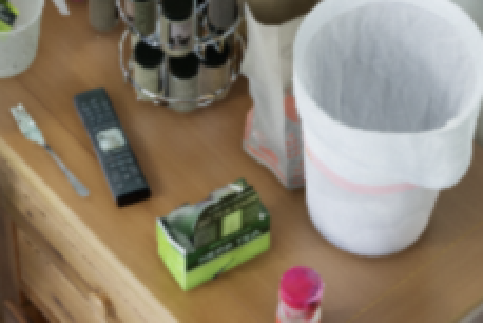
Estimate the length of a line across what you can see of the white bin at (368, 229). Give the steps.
Real span ~ 17.6 cm
Opposite edges: (306, 178), (421, 233)
Apparent span = sqrt((421 - 306)**2 + (233 - 178)**2) = 127 px
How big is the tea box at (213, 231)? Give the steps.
Real span ~ 15.3 cm
Opposite edges: (162, 258), (265, 206)
Apparent span = sqrt((265 - 162)**2 + (258 - 206)**2) = 115 px
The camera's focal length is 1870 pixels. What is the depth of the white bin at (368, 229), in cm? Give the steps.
Depth = focal length * real span / apparent span = 1870 * 17.6 / 127 = 259.1 cm
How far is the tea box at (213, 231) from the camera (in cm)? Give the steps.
Depth = focal length * real span / apparent span = 1870 * 15.3 / 115 = 248.8 cm
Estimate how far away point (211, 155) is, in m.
2.596
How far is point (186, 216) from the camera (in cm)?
247.7
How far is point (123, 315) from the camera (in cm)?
265.2
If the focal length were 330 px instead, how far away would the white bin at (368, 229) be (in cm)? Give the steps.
Depth = focal length * real span / apparent span = 330 * 17.6 / 127 = 45.7 cm
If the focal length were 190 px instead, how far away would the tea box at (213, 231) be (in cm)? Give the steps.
Depth = focal length * real span / apparent span = 190 * 15.3 / 115 = 25.3 cm
